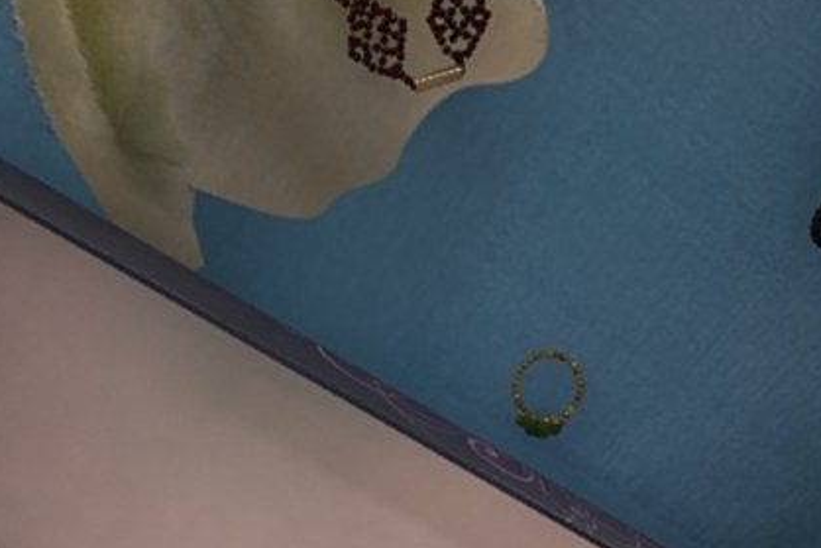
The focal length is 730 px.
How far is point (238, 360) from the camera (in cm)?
20.7
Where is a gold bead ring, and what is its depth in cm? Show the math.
Position in the image: (556, 423)
Edges: (548, 350), (548, 436)
Span in the image = 436 - 350 = 86 px
Real span ≈ 2.4 cm
Distance = focal length · real span / span in the image = 730 · 2.4 / 86 = 20.4 cm
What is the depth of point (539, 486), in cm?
20.6
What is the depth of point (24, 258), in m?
0.20
